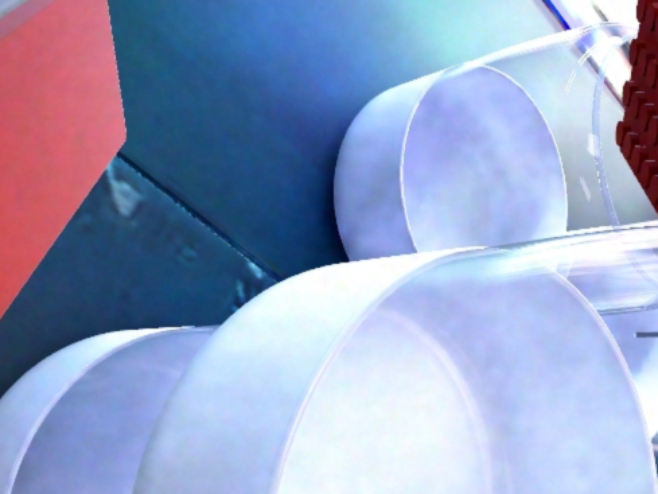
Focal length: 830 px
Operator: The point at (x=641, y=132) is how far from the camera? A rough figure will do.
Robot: approx. 4 inches
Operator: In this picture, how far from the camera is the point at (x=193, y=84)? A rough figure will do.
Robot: approx. 20 inches
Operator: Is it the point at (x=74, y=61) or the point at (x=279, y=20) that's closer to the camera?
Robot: the point at (x=74, y=61)
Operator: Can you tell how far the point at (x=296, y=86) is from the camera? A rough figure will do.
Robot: approx. 22 inches
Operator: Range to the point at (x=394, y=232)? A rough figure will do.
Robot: approx. 20 inches
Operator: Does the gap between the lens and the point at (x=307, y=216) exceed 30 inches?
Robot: no
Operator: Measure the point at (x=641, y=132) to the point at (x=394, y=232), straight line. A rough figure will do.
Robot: approx. 16 inches
